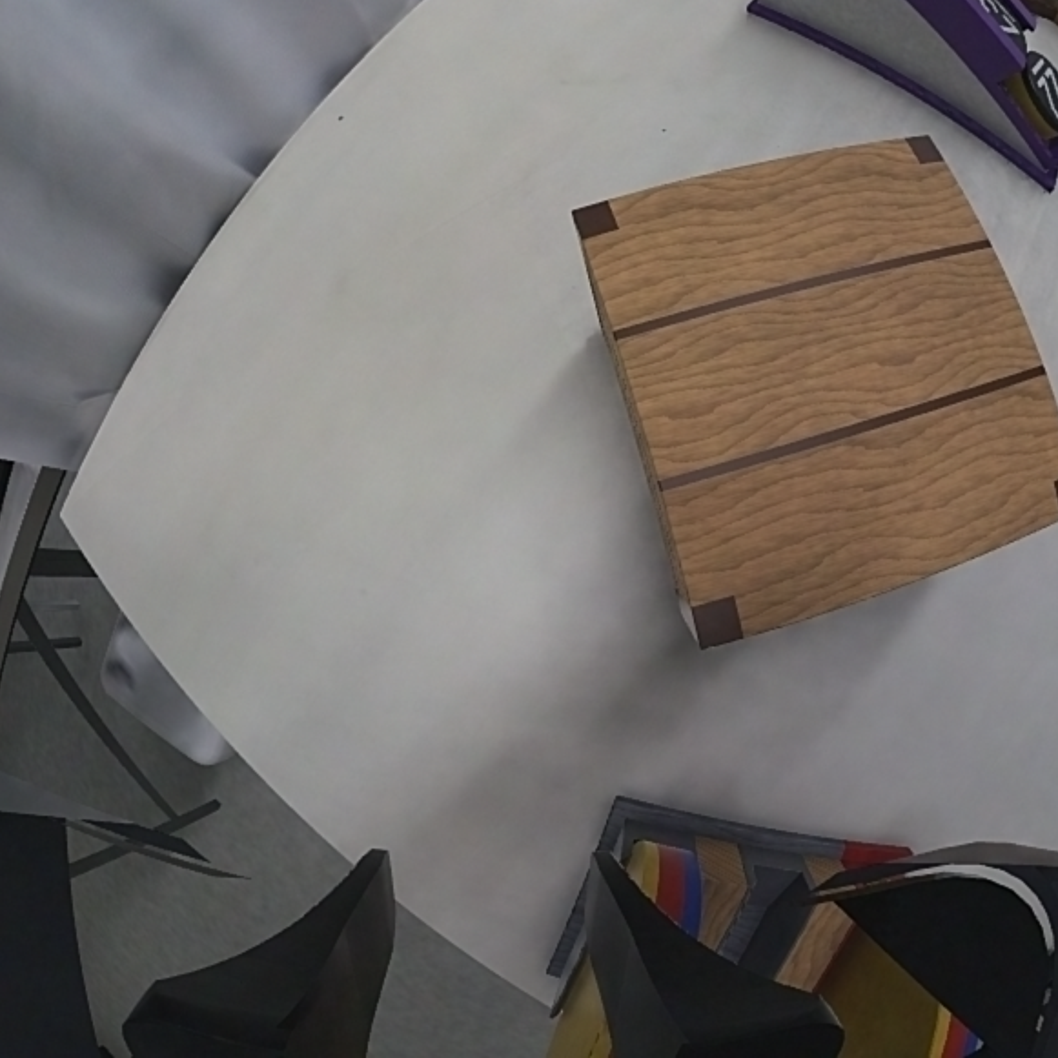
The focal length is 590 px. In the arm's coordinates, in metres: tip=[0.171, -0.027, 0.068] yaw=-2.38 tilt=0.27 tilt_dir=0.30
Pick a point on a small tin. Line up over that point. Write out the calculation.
Small tin: pixel (1051, 115)
Spot straight below the gripper: (574, 722)
Offset right in the image: about 0.277 m
Offset up in the image: about 0.290 m
Image right, in the arm's axes = (cos(yaw), sin(yaw)) = (cos(-2.38), sin(-2.38)) = (-0.724, -0.690)
Image up, in the arm's axes = (-sin(yaw), cos(yaw)) = (0.690, -0.724)
Move = offset right * image right + offset up * image up = 0.277 * (-0.724, -0.690) + 0.290 * (0.690, -0.724) = (0.000, -0.401) m
New position = tip + move = (0.171, -0.027) + (0.000, -0.401) = (0.171, -0.428) m
Distance to move = sqrt(0.000^2 + (-0.401)^2) = 0.401 m
Lined up before the move (within 0.02 m)? 0.401 >= 0.02, so no
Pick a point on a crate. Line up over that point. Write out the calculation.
Crate: pixel (916, 445)
Spot straight below the gripper: (574, 722)
Offset right in the image: about 0.109 m
Offset up in the image: about 0.102 m
Image right, in the arm's axes = (cos(yaw), sin(yaw)) = (cos(-2.38), sin(-2.38)) = (-0.724, -0.690)
Image up, in the arm's axes = (-sin(yaw), cos(yaw)) = (0.690, -0.724)
Move = offset right * image right + offset up * image up = 0.109 * (-0.724, -0.690) + 0.102 * (0.690, -0.724) = (-0.009, -0.149) m
New position = tip + move = (0.171, -0.027) + (-0.009, -0.149) = (0.162, -0.176) m
Distance to move = sqrt((-0.009)^2 + (-0.149)^2) = 0.149 m
Lined up before the move (within 0.02 m)? 0.149 >= 0.02, so no
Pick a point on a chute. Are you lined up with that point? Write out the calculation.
Chute: pixel (887, 15)
Spot straight below the gripper: (574, 722)
Offset right in the image: about 0.190 m
Offset up in the image: about 0.349 m
Image right, in the arm's axes = (cos(yaw), sin(yaw)) = (cos(-2.38), sin(-2.38)) = (-0.724, -0.690)
Image up, in the arm's axes = (-sin(yaw), cos(yaw)) = (0.690, -0.724)
Move = offset right * image right + offset up * image up = 0.190 * (-0.724, -0.690) + 0.349 * (0.690, -0.724) = (0.103, -0.384) m
New position = tip + move = (0.171, -0.027) + (0.103, -0.384) = (0.274, -0.411) m
Distance to move = sqrt(0.103^2 + (-0.384)^2) = 0.398 m
Lined up (within 0.02 m)? 0.398 >= 0.02, so no
